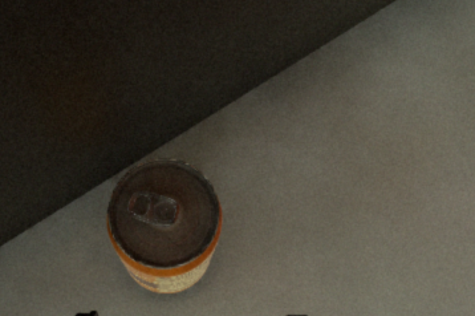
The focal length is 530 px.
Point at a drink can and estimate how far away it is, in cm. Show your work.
Location: (161, 234)
Endpoints: (108, 202), (216, 245)
Span in pixels = sqrt((216 - 108)**2 + (245 - 202)**2) = 116 px
Real span ~ 5.5 cm
Depth = focal length * real span / span in pixels = 530 * 5.5 / 116 = 25.1 cm
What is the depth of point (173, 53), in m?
0.269
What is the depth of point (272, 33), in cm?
32.7
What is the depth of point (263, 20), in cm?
30.2
